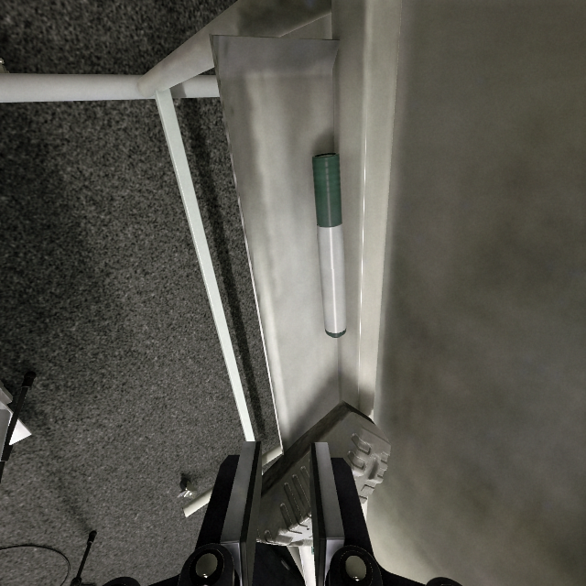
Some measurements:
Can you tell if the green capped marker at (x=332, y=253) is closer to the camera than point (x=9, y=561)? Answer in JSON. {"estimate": true}
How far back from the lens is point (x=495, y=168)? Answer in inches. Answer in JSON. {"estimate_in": 15.2}
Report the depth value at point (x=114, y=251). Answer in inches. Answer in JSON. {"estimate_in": 29.2}
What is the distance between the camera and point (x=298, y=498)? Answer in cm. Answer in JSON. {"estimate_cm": 24.5}
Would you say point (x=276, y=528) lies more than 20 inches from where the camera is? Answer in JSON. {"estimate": false}
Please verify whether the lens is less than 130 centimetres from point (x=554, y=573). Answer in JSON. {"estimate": true}
